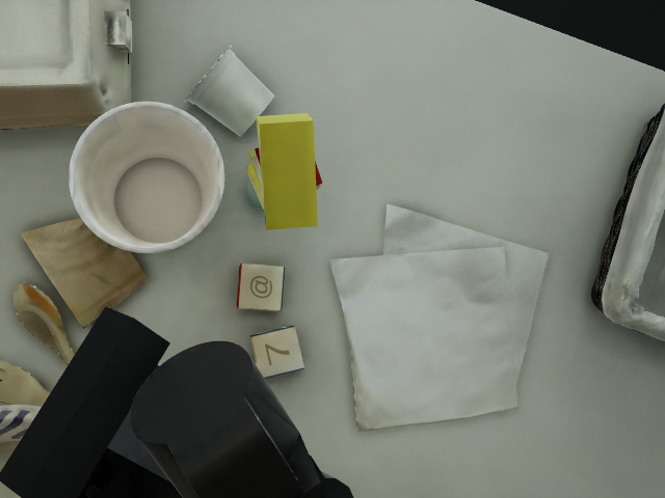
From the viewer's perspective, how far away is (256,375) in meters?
0.396

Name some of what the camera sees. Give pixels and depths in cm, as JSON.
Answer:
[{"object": "wooden spoon", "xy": [26, 307], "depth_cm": 64.9}, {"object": "paper cup", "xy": [142, 199], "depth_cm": 66.0}, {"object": "white paper napkins", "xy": [458, 363], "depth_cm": 68.2}, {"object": "small white container", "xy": [238, 105], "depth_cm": 64.1}]

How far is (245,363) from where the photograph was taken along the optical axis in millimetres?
398

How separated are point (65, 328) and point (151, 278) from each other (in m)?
0.067

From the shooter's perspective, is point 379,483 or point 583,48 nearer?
point 379,483

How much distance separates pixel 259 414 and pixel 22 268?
12.74 inches

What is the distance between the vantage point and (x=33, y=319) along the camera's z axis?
0.649 metres

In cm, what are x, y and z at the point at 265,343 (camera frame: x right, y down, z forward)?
(-4.5, 6.4, 63.9)

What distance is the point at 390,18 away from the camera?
2.294 feet

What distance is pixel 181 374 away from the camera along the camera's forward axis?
41.0 cm

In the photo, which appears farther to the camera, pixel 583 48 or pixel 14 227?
pixel 583 48

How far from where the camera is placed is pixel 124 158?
2.088ft

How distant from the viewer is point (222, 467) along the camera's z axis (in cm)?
37.0

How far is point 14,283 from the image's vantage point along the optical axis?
0.653 m

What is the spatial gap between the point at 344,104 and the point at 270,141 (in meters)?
0.193

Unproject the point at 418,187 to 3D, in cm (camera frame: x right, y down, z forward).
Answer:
(6.2, -4.5, 69.2)

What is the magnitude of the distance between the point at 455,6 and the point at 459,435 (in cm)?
31.3
